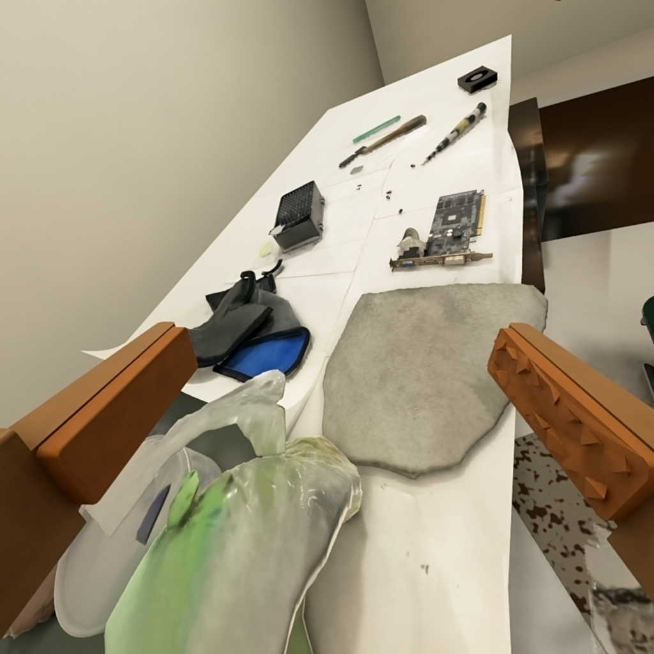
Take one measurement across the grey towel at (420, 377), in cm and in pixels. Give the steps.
Real size ~ 21.7 cm
Opposite edges: (377, 468), (466, 283)
Apparent size = sqrt((466 - 377)**2 + (468 - 283)**2) = 205 px
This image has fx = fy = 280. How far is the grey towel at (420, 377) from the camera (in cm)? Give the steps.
Depth = focal length * real size / apparent size = 280 * 21.7 / 205 = 29.6 cm
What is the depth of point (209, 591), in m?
0.17
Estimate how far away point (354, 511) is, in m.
0.23
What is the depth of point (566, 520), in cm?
72.7
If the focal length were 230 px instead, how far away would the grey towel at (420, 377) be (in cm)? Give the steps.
Depth = focal length * real size / apparent size = 230 * 21.7 / 205 = 24.3 cm
